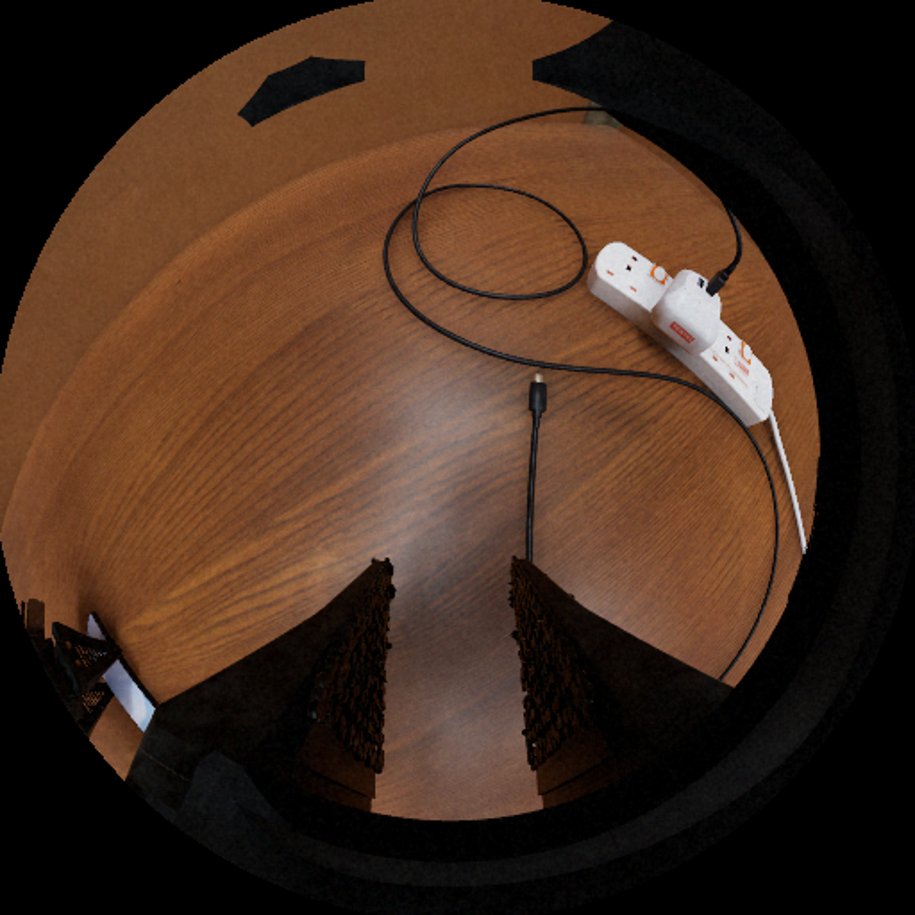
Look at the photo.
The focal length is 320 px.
move to the white charger plug near <690, 331> in tool frame:
164 mm to the right, 83 mm up, 111 mm forward
required end effector move to reach the surface at <161, 615>:
244 mm to the left, 114 mm down, 28 mm forward
fingertips to the surface at <352, 562>:
107 mm
finger alignment to the surface at <545, 181>:
108 mm to the right, 250 mm up
the surface at <545, 181> distance along gripper axis:
282 mm
